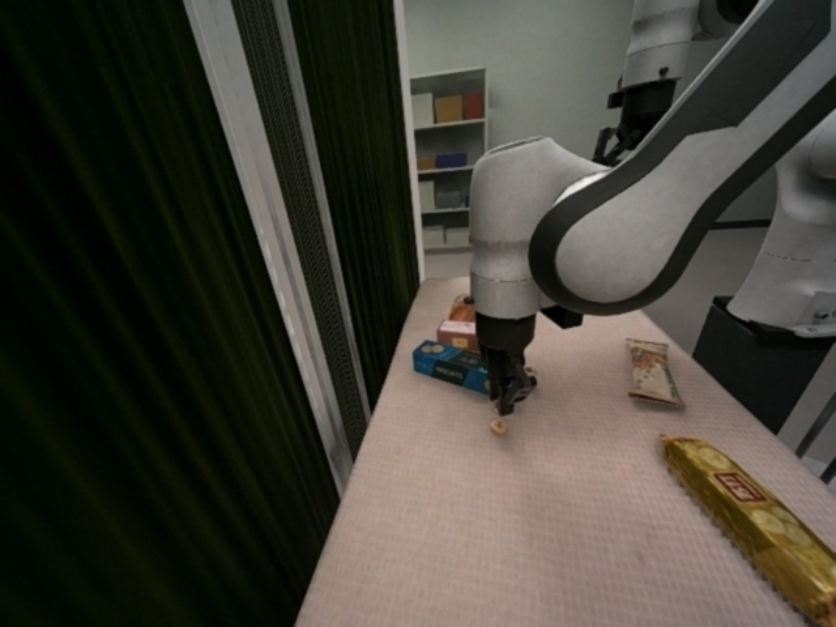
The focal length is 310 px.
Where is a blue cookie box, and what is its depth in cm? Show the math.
Position in the image: (457, 366)
Opposite edges: (448, 382), (459, 347)
Size in the image = sqrt((459 - 448)**2 + (382 - 347)**2) = 37 px
Real size ~ 7.1 cm
Distance from the camera = focal length * real size / size in the image = 310 * 7.1 / 37 = 59.5 cm
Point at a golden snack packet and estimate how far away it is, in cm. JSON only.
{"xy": [698, 464], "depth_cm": 36.4}
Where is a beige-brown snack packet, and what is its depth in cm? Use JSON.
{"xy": [662, 389], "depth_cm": 50.5}
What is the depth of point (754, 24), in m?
0.156
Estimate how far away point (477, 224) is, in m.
0.324
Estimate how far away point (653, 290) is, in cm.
21.0
